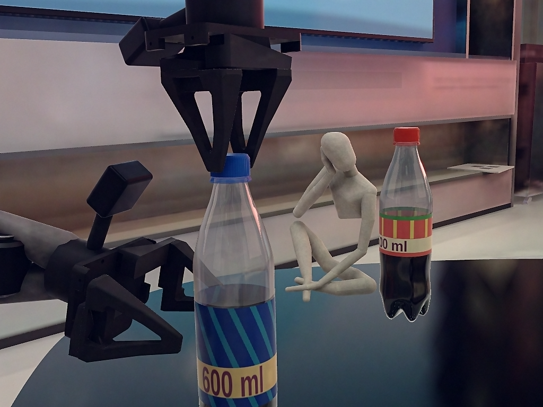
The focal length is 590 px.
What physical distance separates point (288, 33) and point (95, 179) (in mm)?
1720

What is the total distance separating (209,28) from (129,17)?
4.893ft

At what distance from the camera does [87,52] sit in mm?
1677

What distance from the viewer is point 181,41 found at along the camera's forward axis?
427 mm

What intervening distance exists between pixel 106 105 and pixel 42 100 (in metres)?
0.189

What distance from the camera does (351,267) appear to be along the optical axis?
844mm

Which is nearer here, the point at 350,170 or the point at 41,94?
the point at 350,170

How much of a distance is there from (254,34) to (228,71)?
0.123 feet

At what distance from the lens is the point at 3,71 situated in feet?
5.043

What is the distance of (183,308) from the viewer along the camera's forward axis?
54.4 centimetres

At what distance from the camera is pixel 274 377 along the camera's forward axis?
0.460m

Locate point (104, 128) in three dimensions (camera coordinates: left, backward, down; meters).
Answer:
(0.495, -1.736, -0.222)

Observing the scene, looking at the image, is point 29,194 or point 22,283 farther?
point 29,194

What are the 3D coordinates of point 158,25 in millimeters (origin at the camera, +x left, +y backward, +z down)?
(90, -470, -142)

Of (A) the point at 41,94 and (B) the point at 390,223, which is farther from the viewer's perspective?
(A) the point at 41,94

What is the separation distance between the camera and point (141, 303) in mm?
443

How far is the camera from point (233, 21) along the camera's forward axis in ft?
1.322

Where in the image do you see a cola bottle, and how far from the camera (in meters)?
(222,246), 0.429 meters
